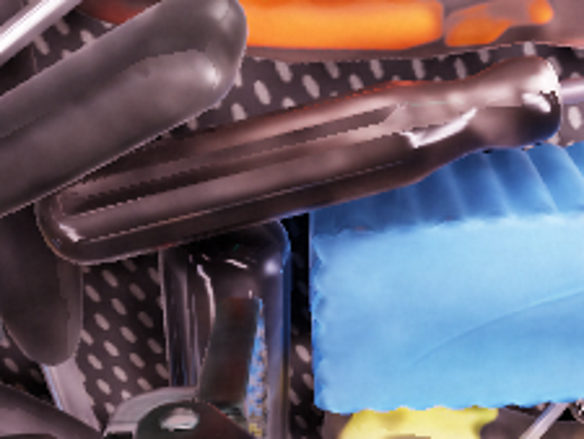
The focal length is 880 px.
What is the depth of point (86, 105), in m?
0.121
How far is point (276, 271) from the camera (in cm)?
17.1
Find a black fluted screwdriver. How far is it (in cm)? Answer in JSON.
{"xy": [317, 146], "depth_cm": 15.4}
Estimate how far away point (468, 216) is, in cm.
15.7
